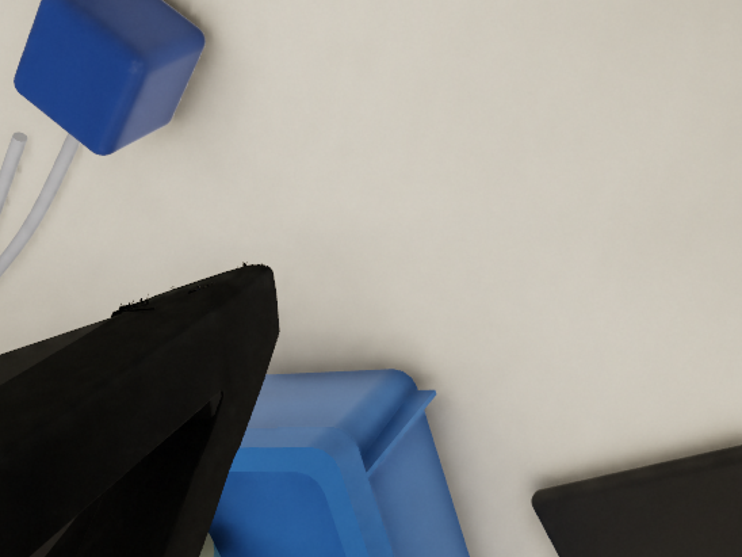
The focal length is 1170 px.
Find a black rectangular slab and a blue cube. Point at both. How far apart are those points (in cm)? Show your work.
Black rectangular slab: at (620, 534), depth ≈ 40.8 cm
Blue cube: at (106, 63), depth ≈ 38.9 cm
Gap in the image plane ≈ 23.8 cm
Depth gap = 40.8 - 38.9 = 1.9 cm
Distance = √(gap in the image plane² + depth gap²) = √(23.8² + 1.9²) = 23.9 cm
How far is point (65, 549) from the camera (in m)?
0.132
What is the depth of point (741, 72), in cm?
34.4
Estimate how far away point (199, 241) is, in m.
0.456
